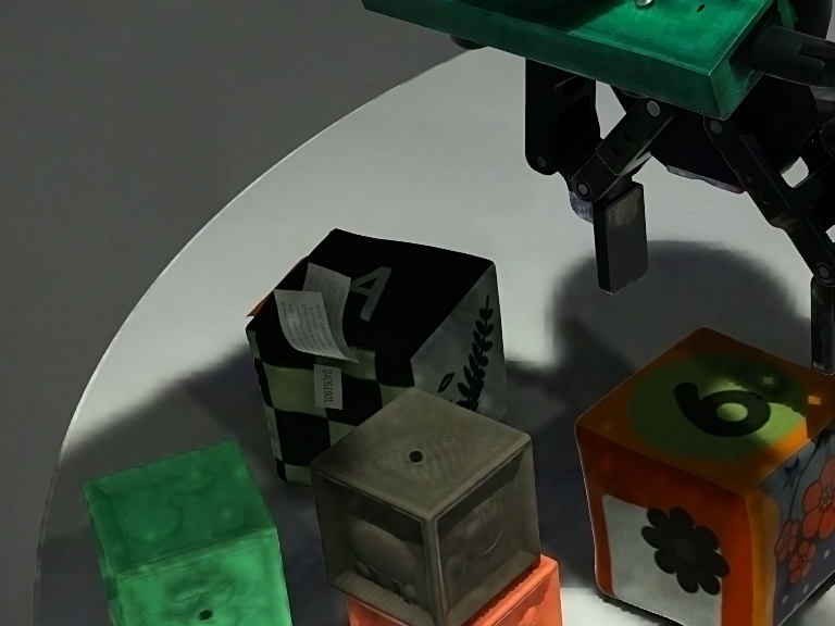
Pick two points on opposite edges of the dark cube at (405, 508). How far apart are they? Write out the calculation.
Physical size ≈ 7.5 cm
Edges: (316, 516), (536, 498)
Size in the image = √((536 − 316)² + (516 − 498)²) = 221 px
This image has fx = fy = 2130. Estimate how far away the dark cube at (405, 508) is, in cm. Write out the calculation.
Depth = focal length × physical size ÷ size in the image = 2130 × 7.5 ÷ 221 = 72.3 cm
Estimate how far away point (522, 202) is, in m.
1.054
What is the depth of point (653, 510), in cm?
74.8
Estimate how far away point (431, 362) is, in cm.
81.8
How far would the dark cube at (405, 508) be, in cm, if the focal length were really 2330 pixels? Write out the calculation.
Depth = focal length × physical size ÷ size in the image = 2330 × 7.5 ÷ 221 = 79.1 cm
